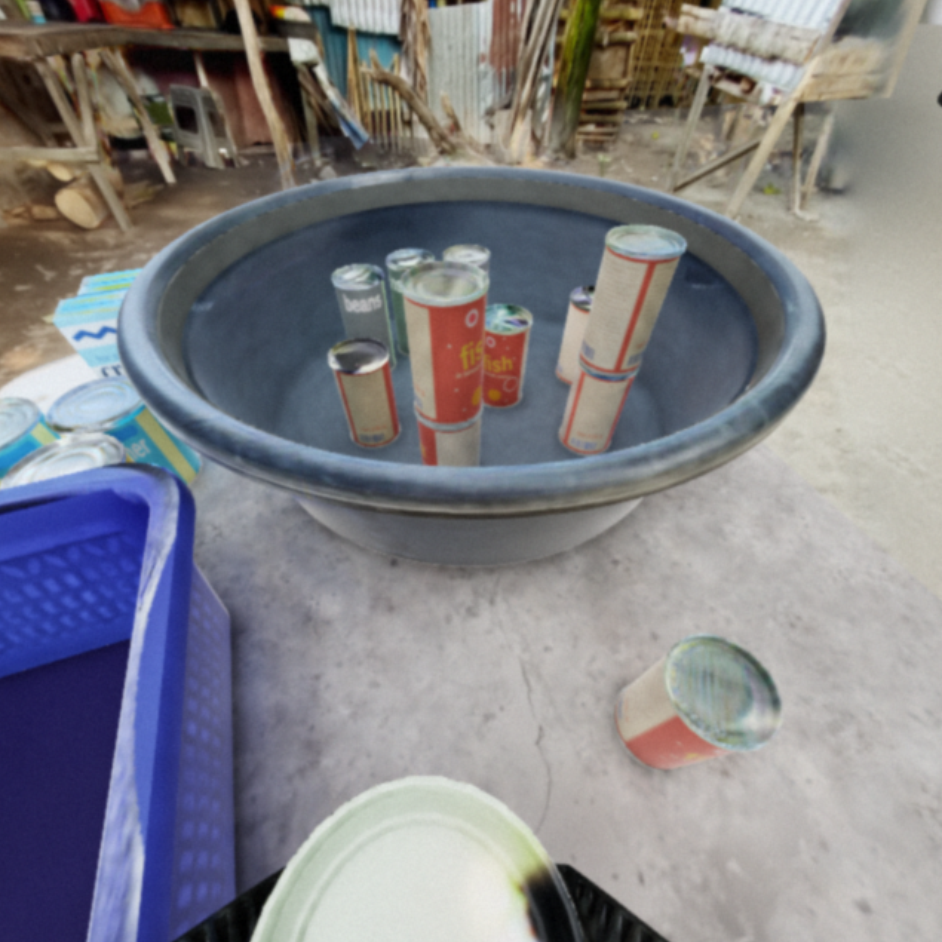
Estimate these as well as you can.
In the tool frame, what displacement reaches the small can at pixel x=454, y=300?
right 0.1in, then up 6.8in, then forward 5.8in
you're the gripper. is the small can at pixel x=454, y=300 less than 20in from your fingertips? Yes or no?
yes
